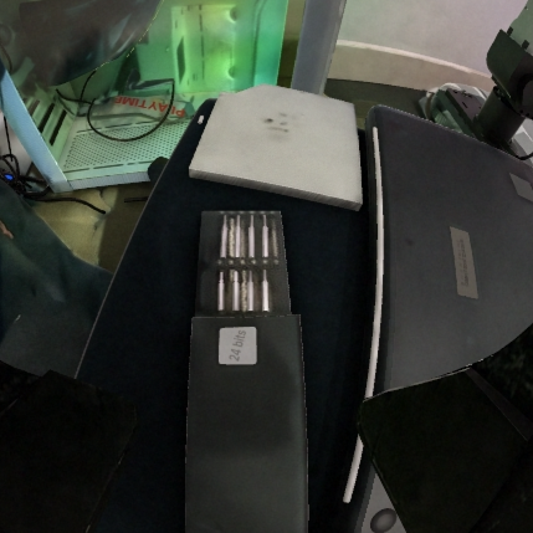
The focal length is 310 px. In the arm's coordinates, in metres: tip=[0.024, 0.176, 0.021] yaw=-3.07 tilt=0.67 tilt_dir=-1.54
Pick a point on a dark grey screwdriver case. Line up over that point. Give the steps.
Dark grey screwdriver case: at (256, 321)
Where the gripper would land: (241, 402)
Gap right in the image ≈ 0.007 m
Gap up in the image ≈ 0.041 m
Image right, in the arm's axes = (cos(yaw), sin(yaw)) = (cos(-3.07), sin(-3.07)) = (-0.997, -0.072)
Image up, in the arm's axes = (-sin(yaw), cos(yaw)) = (0.072, -0.997)
Move = gap right * image right + gap up * image up = 0.007 * (-0.997, -0.072) + 0.041 * (0.072, -0.997) = (-0.004, -0.041) m
Target = tip + move = (0.024, 0.176) + (-0.004, -0.041) = (0.020, 0.135) m
Distance to move = sqrt((-0.004)^2 + (-0.041)^2) = 0.041 m
Lined up before moving (within 0.02 m)? 0.041 >= 0.02, so no
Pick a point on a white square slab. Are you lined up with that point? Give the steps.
White square slab: at (273, 158)
Where the gripper would land: (241, 402)
Gap right in the image ≈ 0.022 m
Gap up in the image ≈ 0.158 m
Image right, in the arm's axes = (cos(yaw), sin(yaw)) = (cos(-3.07), sin(-3.07)) = (-0.997, -0.072)
Image up, in the arm's axes = (-sin(yaw), cos(yaw)) = (0.072, -0.997)
Move = gap right * image right + gap up * image up = 0.022 * (-0.997, -0.072) + 0.158 * (0.072, -0.997) = (-0.011, -0.159) m
Target = tip + move = (0.024, 0.176) + (-0.011, -0.159) = (0.013, 0.017) m
Distance to move = sqrt((-0.011)^2 + (-0.159)^2) = 0.159 m
Lined up (within 0.02 m)? 0.159 >= 0.02, so no
